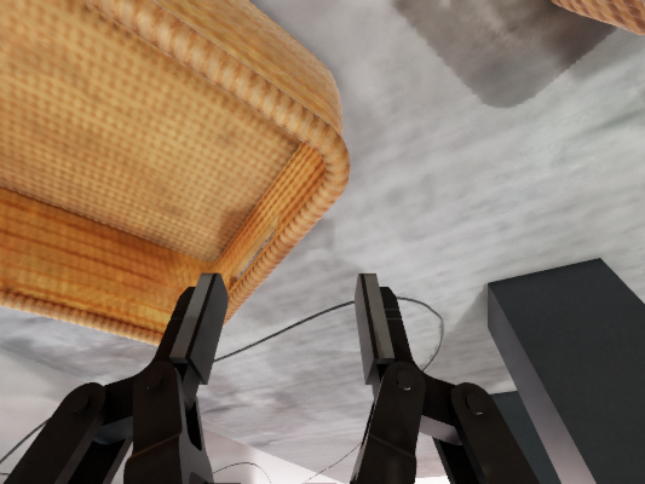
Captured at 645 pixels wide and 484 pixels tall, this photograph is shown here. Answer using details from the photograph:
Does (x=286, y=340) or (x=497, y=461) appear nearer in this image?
(x=497, y=461)

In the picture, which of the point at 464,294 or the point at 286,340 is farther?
the point at 286,340

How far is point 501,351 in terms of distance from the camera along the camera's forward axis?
0.48 metres

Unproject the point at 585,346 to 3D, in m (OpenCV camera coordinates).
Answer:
(0.300, 0.120, 0.346)

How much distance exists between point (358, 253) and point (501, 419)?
312 mm

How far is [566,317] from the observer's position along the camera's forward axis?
373 millimetres

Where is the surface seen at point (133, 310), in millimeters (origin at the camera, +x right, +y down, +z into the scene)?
(-198, 71, 300)

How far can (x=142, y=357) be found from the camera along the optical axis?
591 millimetres

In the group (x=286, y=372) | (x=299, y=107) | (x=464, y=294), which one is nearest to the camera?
(x=299, y=107)

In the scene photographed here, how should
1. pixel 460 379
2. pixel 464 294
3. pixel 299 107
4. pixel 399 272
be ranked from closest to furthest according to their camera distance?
pixel 299 107 < pixel 399 272 < pixel 464 294 < pixel 460 379

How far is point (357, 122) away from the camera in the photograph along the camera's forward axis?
0.27 m

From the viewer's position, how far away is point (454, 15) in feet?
0.71

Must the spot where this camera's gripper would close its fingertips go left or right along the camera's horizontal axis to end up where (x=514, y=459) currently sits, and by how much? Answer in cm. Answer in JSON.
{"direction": "right", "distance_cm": 6.1}

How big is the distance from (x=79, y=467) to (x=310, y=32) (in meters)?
0.27

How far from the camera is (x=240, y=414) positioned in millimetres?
860

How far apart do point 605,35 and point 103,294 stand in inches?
19.28

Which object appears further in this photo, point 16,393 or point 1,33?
point 16,393

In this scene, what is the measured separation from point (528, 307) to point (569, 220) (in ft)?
0.39

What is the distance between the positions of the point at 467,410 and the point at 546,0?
28.1 centimetres

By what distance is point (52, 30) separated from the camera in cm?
20.7

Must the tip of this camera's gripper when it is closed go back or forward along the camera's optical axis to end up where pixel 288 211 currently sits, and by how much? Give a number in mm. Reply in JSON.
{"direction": "forward", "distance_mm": 94}

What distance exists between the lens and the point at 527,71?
9.67 inches

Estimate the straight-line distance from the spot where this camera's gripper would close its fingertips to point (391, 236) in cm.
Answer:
26.7

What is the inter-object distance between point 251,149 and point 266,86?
0.15 meters

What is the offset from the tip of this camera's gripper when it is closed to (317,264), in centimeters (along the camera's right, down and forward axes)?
(0.6, 1.0, 28.0)

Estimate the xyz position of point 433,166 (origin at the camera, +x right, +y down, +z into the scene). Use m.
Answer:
(0.113, -0.078, 0.304)

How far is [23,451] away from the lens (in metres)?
1.20
